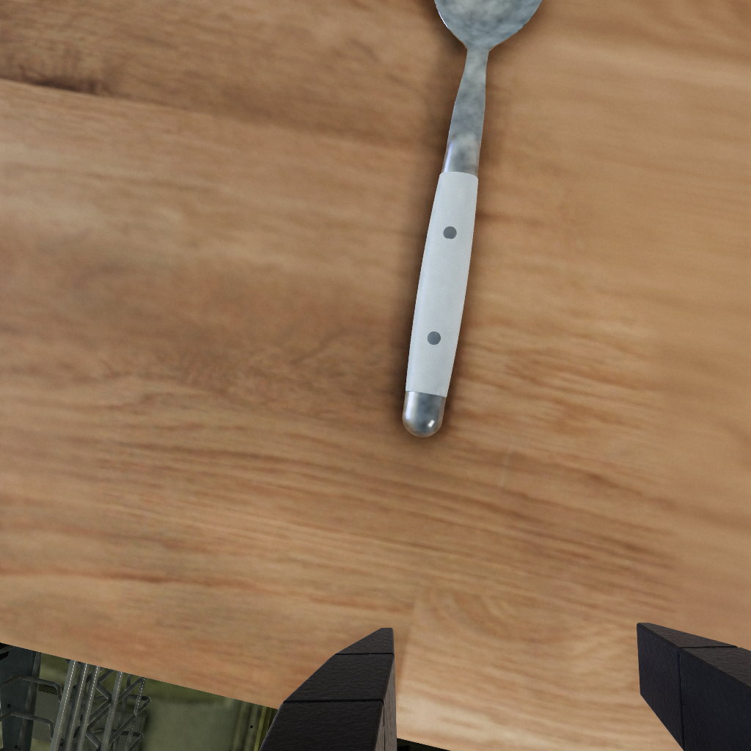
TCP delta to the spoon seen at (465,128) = Left by 0.4 centimetres / up by 15.7 centimetres / forward by 4.9 centimetres
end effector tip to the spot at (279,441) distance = 10.5 centimetres
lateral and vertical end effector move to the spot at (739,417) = Right by 8.9 centimetres / up by 5.9 centimetres
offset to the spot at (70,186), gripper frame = Left by 14.8 centimetres / up by 14.4 centimetres / forward by 6.5 centimetres
